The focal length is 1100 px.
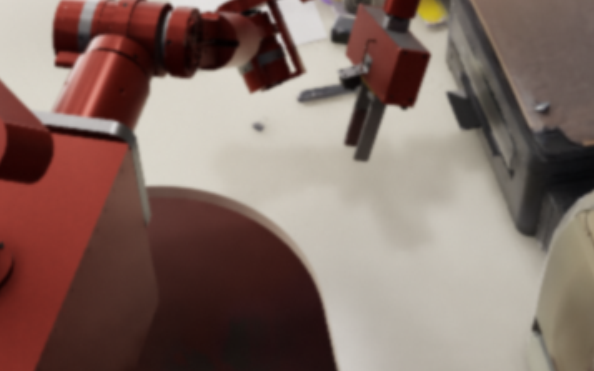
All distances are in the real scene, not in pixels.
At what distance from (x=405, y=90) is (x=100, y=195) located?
0.577 metres

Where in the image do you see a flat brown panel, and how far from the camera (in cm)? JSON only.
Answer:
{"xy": [591, 69], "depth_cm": 141.6}

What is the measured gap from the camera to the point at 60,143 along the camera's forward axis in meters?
0.935

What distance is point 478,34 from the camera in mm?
1494

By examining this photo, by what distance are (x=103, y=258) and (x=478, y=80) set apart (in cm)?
74.0

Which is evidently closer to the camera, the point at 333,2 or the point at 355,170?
the point at 355,170

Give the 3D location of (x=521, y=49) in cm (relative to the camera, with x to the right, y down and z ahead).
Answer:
(29.1, -17.7, 144.4)

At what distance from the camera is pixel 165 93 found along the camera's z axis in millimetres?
1639

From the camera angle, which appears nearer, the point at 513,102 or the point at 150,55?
the point at 150,55

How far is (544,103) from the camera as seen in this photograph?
4.490ft

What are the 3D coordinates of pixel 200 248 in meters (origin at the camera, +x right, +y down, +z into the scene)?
(-0.210, 0.138, 2.393)

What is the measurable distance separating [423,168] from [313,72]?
9.82 inches

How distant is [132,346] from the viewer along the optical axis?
102.8 cm

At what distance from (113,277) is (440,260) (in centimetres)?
58.9

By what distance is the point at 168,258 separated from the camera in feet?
7.795

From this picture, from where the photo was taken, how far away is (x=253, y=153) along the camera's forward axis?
1554mm

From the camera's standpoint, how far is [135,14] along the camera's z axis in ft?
3.692

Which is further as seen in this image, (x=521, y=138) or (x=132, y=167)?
(x=521, y=138)
